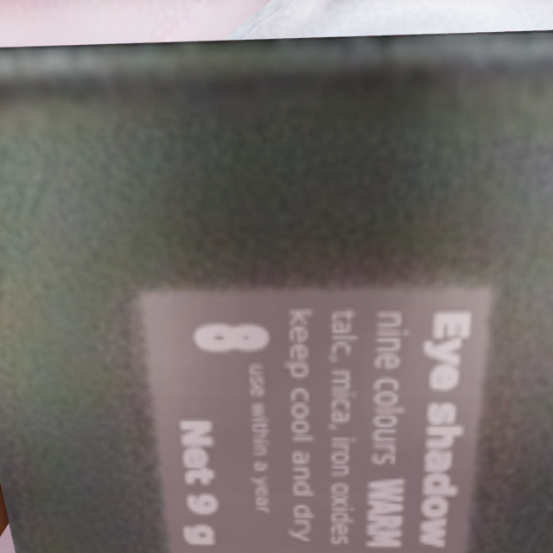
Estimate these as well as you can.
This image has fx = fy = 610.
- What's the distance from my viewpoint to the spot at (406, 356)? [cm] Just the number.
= 5.2
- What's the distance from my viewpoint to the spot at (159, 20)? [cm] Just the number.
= 9.2
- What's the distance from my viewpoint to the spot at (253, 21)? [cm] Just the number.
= 7.9
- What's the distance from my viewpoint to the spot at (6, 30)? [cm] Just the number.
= 9.3
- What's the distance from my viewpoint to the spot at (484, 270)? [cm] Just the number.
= 4.9
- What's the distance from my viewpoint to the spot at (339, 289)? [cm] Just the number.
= 5.0
